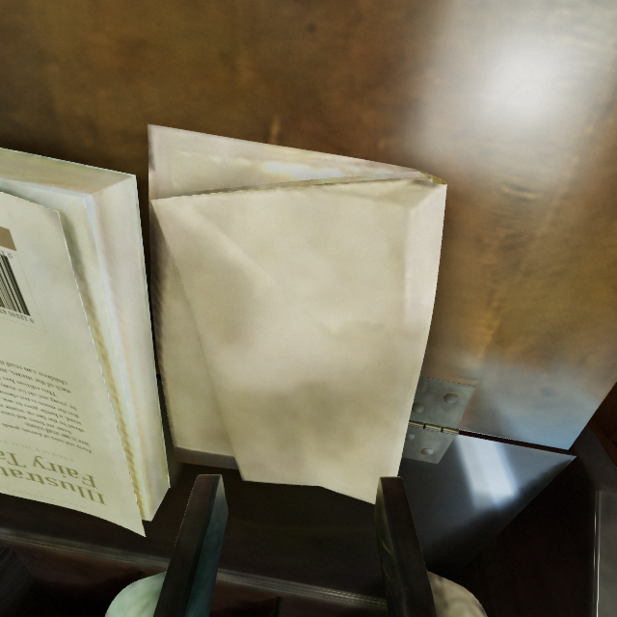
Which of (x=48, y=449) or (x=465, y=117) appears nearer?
(x=465, y=117)

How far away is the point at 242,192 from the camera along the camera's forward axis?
11.4cm

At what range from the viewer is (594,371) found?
0.154 m

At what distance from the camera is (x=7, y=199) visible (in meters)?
0.095

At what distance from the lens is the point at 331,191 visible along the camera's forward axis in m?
0.110

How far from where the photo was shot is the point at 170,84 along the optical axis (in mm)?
119

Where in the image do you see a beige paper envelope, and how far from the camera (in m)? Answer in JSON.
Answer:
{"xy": [295, 245], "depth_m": 0.121}

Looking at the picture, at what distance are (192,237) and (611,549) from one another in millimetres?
223

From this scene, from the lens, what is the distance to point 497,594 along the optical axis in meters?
0.214

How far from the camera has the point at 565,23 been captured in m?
0.104

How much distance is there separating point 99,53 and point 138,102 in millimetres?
17

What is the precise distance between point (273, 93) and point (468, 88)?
0.063 meters

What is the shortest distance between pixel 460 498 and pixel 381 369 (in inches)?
4.68

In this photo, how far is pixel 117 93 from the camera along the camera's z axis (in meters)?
0.121

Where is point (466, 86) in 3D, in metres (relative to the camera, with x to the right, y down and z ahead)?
(0.050, -0.071, 0.112)

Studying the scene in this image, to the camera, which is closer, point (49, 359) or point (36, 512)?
point (49, 359)

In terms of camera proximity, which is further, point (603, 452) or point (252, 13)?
point (603, 452)

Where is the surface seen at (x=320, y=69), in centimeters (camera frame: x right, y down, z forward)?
(0.4, -7.7, 11.3)
